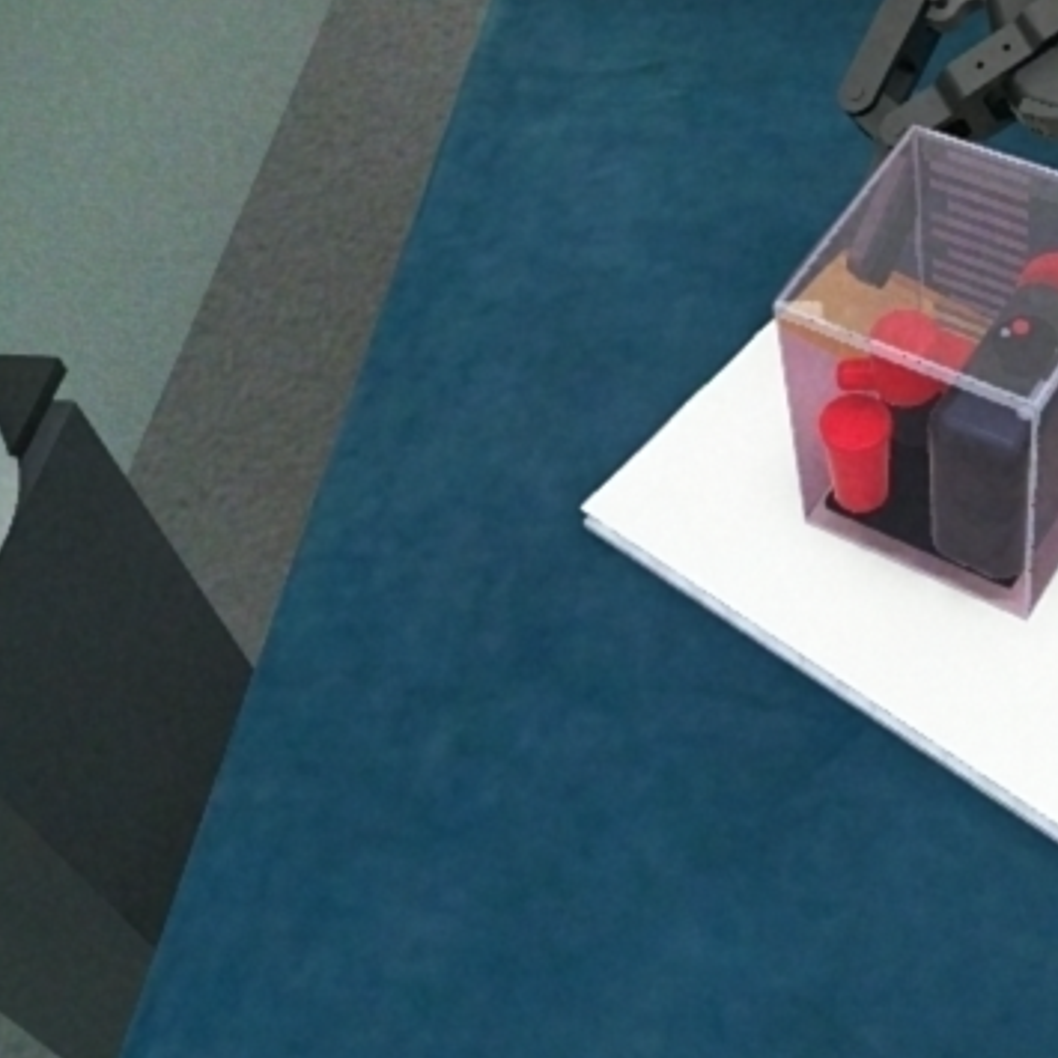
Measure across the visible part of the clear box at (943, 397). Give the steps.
Actual size ≈ 13.1 cm
Edge pixels: (874, 554), (1046, 167)
Apparent size = √((1046 - 874)² + (554 - 167)²) = 424 px
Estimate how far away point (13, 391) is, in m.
0.651
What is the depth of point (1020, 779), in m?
0.501
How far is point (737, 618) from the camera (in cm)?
55.3
